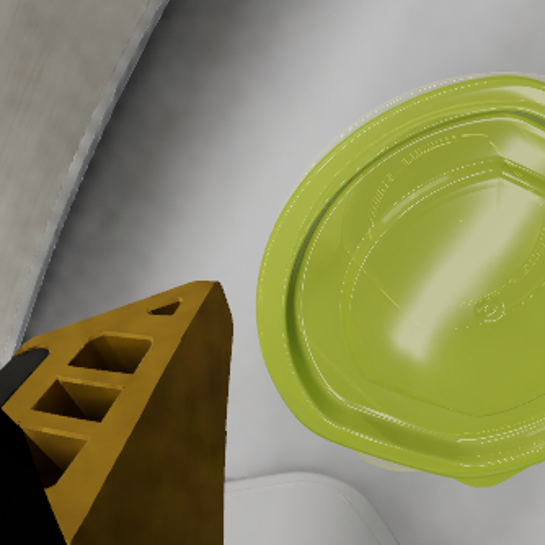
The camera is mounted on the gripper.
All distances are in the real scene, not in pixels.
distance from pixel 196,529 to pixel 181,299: 4 centimetres
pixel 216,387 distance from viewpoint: 11 centimetres
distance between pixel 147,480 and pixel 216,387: 3 centimetres
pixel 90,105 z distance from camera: 18 centimetres
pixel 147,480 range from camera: 8 centimetres
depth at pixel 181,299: 10 centimetres
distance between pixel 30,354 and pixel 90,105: 11 centimetres
